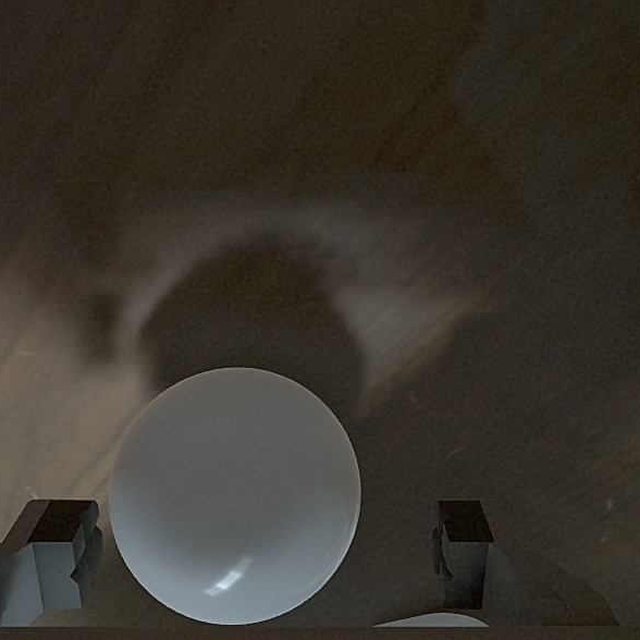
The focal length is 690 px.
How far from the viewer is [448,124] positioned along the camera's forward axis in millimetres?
135

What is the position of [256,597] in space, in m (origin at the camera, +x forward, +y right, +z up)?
(0.145, -0.013, -0.057)

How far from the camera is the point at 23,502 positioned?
0.231m

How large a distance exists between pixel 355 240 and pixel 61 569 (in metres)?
0.094

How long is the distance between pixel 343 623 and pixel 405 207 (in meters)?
0.189

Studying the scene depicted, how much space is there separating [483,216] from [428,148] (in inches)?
0.80

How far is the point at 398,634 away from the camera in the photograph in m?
0.111

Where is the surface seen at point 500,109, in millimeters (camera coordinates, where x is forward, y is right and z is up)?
(133, 35, 40)

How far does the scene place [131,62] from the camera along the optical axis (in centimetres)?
13.1

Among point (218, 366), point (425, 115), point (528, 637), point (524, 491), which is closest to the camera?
point (528, 637)

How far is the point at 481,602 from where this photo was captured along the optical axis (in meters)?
0.150

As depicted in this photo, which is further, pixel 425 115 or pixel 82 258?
pixel 82 258

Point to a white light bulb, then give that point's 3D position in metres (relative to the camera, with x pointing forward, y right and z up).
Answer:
[212,526], at (0.140, -0.022, -0.041)

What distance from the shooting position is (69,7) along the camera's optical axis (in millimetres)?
125

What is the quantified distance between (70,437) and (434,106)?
0.143 m

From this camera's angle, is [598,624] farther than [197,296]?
No

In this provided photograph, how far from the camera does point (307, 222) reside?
0.499 ft

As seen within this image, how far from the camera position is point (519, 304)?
6.44 inches
